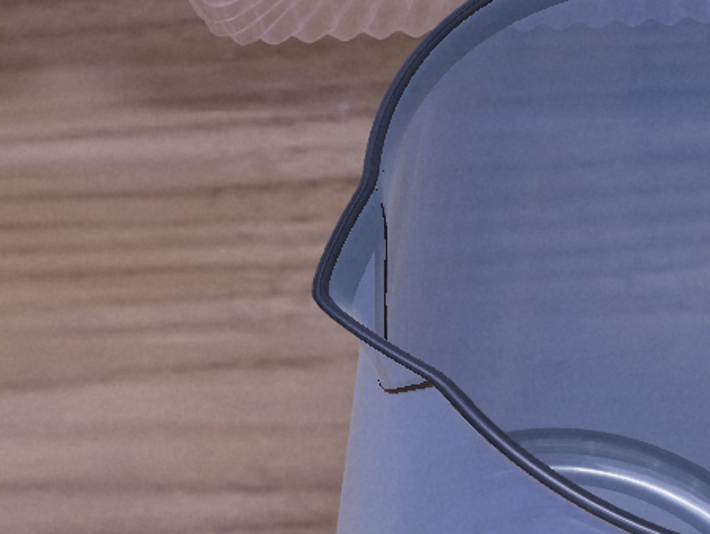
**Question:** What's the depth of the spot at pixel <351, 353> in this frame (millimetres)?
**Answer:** 269 millimetres

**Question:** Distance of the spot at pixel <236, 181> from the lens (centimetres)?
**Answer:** 28.7 centimetres

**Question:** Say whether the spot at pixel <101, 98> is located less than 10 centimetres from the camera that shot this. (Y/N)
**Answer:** N

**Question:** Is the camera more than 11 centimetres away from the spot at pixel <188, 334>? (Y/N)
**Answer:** Y

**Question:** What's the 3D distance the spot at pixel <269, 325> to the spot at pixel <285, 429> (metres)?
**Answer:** 0.018 metres

